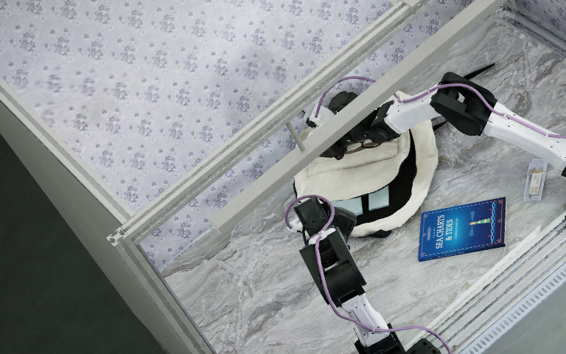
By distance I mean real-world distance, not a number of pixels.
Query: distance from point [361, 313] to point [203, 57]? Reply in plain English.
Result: approx 3 feet
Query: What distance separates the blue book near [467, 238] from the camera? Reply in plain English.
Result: 14 feet from the camera.
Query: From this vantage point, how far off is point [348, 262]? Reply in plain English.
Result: It's about 12 feet away.
